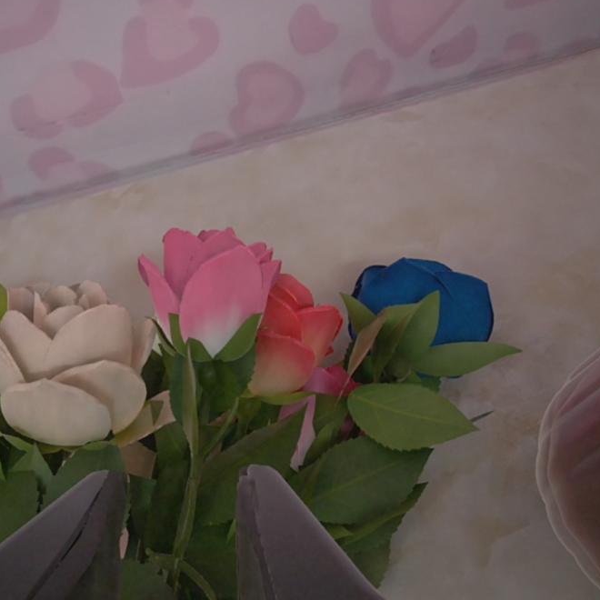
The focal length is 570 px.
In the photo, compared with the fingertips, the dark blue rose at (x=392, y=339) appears higher.
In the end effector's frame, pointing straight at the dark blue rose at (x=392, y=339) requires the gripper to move down.
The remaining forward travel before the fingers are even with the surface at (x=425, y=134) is 33.2 cm.
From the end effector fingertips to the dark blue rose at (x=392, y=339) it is 16.1 cm.
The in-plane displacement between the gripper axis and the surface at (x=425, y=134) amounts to 14.3 cm right and 3.1 cm up.
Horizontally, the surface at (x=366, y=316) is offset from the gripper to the right.
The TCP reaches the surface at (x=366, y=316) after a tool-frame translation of 6.8 cm right, 3.7 cm down and 16.8 cm forward.
